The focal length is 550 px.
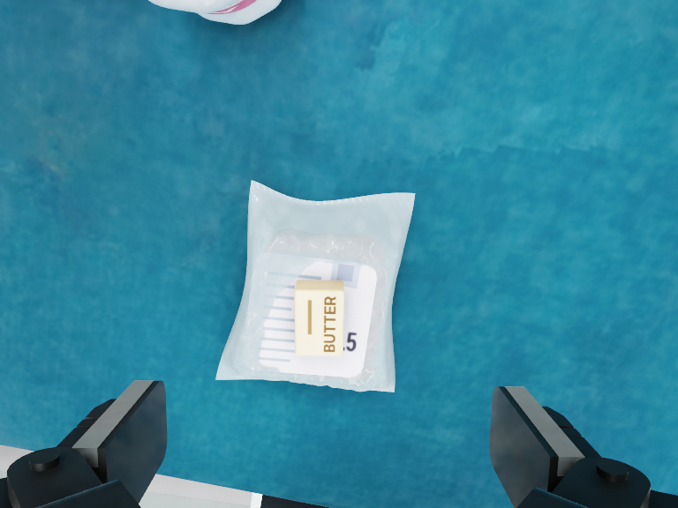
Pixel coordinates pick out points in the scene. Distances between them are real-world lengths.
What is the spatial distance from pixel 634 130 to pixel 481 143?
8.3 centimetres

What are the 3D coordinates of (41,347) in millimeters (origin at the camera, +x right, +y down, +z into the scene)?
(-192, 61, 348)

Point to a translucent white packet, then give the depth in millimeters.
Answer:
(364, 252), 289 millimeters

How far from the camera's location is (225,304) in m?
0.34

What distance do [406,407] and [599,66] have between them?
23.3cm

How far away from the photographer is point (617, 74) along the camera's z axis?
294mm

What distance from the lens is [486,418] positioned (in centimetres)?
36.7

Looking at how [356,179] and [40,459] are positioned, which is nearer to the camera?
[40,459]

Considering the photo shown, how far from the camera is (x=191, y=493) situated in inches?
50.83

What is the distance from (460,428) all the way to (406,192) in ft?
0.55

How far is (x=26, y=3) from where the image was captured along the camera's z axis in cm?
28.0

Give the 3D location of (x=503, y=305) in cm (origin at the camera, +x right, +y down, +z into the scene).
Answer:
(10.1, 3.2, 33.9)

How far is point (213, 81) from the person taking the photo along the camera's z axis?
0.29m

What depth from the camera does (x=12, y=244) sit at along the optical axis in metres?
0.32

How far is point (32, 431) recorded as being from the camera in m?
0.37

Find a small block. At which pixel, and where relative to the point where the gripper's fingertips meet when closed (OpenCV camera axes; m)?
(327, 325), offset (-0.003, -0.004, 0.138)

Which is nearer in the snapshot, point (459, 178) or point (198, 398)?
point (459, 178)

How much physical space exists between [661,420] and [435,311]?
0.17m

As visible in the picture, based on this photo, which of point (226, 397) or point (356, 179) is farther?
point (226, 397)
